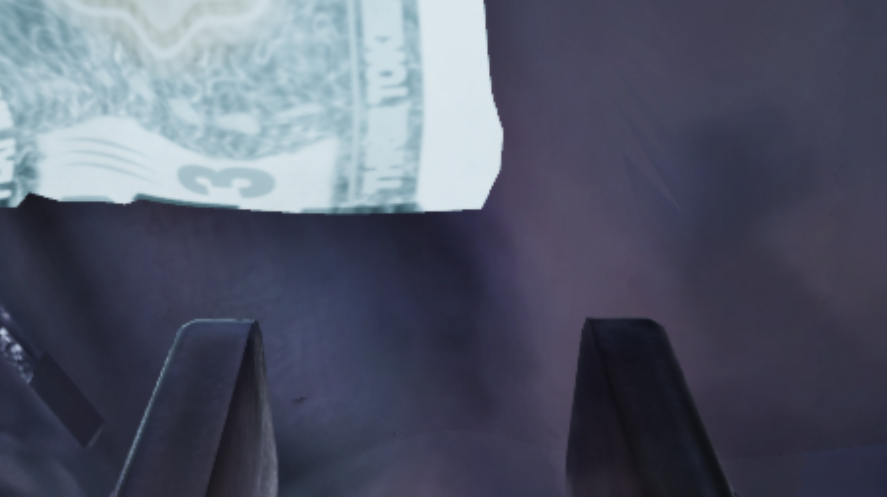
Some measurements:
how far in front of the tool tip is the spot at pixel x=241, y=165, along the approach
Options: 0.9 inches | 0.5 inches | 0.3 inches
0.9 inches
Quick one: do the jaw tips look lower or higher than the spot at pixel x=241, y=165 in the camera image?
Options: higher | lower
lower
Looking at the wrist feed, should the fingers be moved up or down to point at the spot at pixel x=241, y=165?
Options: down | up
up
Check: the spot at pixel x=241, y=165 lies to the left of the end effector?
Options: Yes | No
Yes
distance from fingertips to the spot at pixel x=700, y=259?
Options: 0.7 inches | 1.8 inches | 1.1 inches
1.8 inches
